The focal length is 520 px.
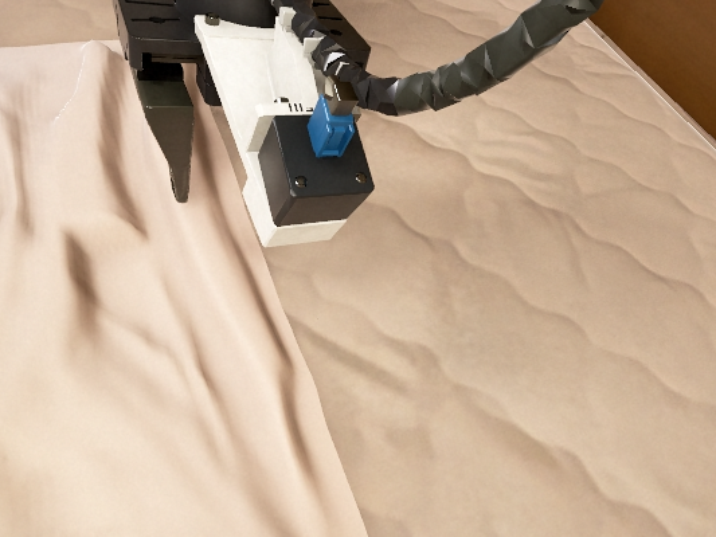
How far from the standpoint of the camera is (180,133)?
0.741 feet

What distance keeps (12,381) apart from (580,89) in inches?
19.68

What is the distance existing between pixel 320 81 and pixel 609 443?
0.241 meters

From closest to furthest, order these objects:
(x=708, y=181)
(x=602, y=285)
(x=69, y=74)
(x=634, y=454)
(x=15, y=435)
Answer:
(x=15, y=435), (x=634, y=454), (x=602, y=285), (x=69, y=74), (x=708, y=181)

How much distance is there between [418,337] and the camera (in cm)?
30.8

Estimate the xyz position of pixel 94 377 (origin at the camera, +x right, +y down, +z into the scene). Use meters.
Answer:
(-0.125, 0.052, 0.248)

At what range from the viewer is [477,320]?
0.321 meters

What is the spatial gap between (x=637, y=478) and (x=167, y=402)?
24.4 centimetres

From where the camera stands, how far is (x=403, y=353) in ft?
0.984

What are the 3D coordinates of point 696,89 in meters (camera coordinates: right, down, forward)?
(0.347, -0.184, 0.539)

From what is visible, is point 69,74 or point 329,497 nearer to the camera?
point 329,497

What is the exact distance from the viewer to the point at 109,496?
218 millimetres

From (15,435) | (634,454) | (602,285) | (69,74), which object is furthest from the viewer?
(69,74)

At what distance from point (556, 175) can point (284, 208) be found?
30.9 centimetres

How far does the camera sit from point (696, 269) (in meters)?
0.376

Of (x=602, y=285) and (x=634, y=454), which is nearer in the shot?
(x=634, y=454)

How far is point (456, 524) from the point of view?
9.85 inches

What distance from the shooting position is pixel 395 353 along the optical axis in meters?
0.299

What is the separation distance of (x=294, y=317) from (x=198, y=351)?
5.8 centimetres

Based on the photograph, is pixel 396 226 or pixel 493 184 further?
pixel 493 184

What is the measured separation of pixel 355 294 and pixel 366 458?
98mm

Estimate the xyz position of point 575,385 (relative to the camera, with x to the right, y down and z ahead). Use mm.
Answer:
(126, 68, 304)

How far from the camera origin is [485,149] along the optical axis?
1.376 feet
